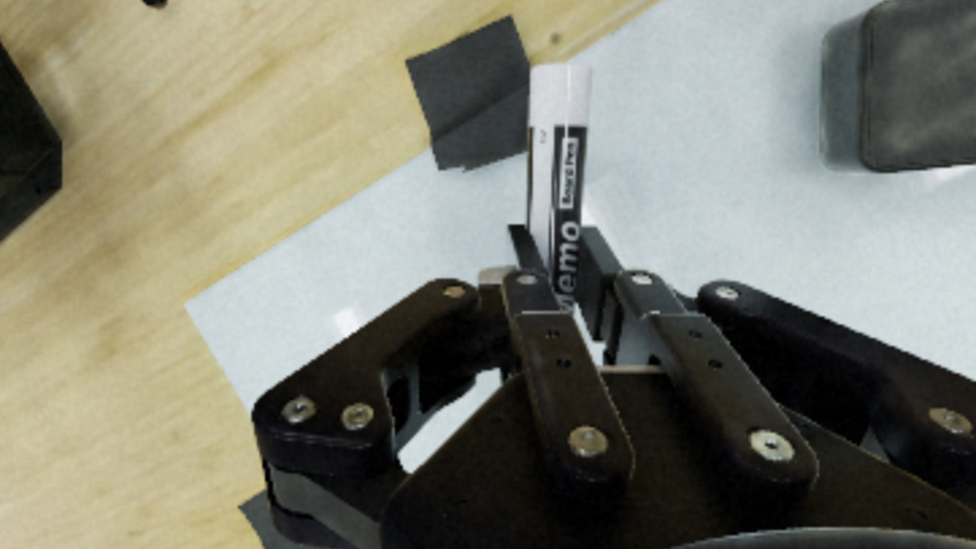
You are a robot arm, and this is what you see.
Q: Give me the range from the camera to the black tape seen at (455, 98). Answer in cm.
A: Maybe 21.6 cm.
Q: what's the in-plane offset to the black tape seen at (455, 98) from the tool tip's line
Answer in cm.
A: Slide 3.2 cm to the left and 3.9 cm up.
